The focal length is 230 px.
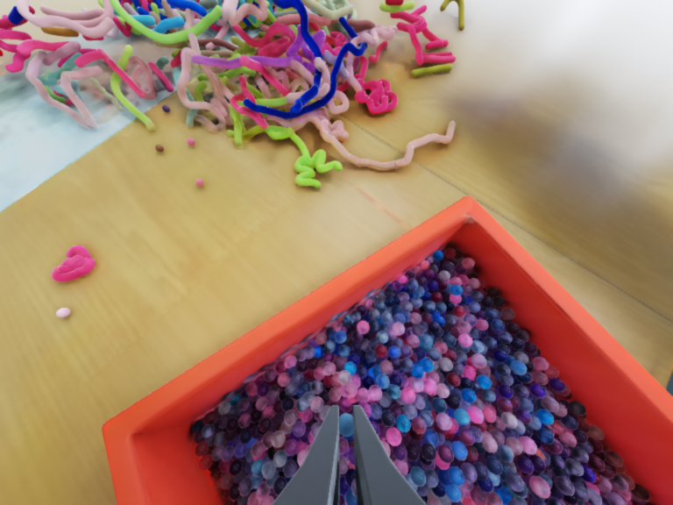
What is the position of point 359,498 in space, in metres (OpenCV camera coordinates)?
(0.007, 0.074, 0.071)

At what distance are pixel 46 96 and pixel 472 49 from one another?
1.499 feet

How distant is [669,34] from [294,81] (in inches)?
17.18

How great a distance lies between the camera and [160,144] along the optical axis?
0.24m

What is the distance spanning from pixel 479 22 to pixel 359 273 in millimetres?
374

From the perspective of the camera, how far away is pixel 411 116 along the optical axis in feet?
0.80

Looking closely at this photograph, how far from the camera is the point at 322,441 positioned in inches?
2.63

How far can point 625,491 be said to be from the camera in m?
0.13

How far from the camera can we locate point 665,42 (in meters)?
0.27

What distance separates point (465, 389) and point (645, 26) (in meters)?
0.47

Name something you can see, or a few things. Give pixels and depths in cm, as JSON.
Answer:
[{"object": "long pale pink strand", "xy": [323, 126], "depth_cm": 22.5}, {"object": "pink looped strand", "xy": [381, 95], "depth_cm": 24.4}, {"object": "pink coiled strand", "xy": [76, 260], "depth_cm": 19.5}]

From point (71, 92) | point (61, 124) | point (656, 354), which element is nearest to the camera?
point (656, 354)

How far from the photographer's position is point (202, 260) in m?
0.20

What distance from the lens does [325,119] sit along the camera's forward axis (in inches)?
8.99

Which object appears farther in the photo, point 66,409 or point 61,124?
point 61,124

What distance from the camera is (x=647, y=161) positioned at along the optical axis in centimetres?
21.6

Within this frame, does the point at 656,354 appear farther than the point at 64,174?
No

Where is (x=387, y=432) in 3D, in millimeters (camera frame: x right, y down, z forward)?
(26, 92, 120)
